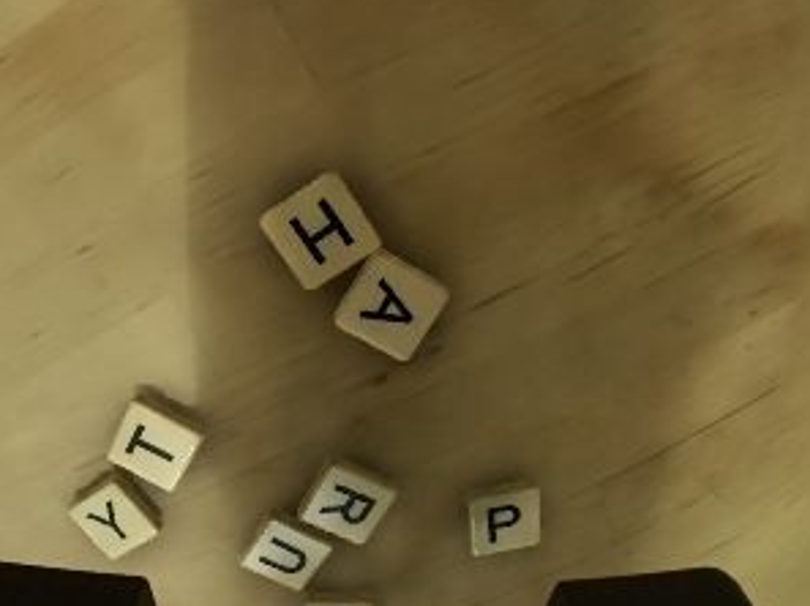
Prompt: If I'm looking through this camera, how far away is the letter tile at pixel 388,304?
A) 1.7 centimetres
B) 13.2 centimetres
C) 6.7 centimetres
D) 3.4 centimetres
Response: B

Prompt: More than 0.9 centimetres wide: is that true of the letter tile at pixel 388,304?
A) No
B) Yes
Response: B

